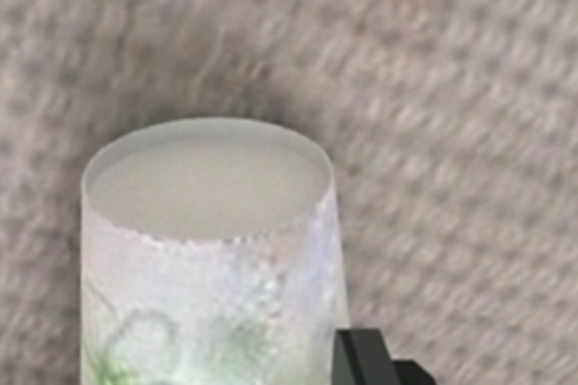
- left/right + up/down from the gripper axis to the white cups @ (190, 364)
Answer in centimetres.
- Right 0.7cm and down 1.4cm
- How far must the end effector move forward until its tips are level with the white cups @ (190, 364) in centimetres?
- 2.8cm
